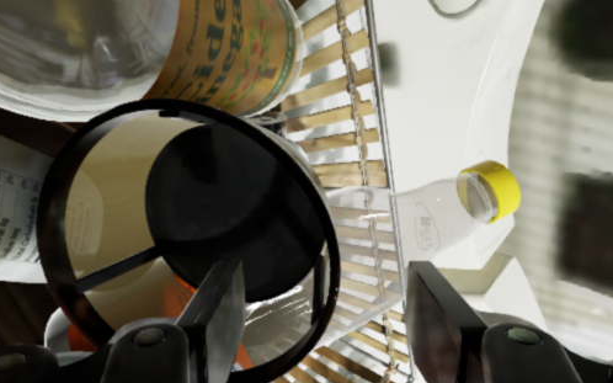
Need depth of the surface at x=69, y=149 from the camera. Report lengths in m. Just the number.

0.105

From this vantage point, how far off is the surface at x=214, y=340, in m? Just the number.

0.075

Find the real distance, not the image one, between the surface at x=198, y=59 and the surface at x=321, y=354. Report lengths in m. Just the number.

0.245

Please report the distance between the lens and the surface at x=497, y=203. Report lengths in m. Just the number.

0.205

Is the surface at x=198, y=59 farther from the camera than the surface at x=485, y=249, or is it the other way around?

surface at x=485, y=249

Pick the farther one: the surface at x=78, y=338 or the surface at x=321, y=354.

surface at x=321, y=354

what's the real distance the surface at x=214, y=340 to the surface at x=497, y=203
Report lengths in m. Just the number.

0.180

